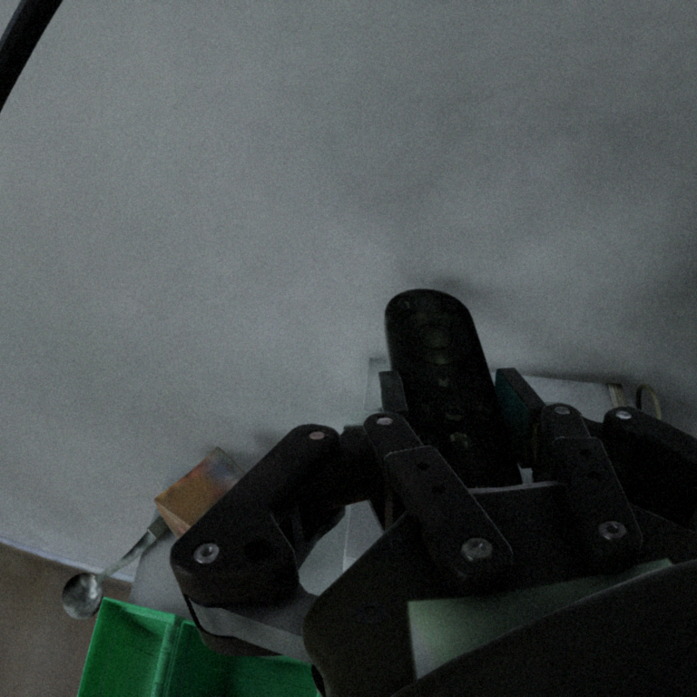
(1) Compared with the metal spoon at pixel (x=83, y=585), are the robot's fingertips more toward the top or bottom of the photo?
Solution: The robot's fingertips are nearer the top of the photo than the metal spoon at pixel (x=83, y=585).
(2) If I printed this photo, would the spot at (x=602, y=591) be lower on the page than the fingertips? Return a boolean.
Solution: True.
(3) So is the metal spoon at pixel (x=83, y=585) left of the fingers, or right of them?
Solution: The answer is left.
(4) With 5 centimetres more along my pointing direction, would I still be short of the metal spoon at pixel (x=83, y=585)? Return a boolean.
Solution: False
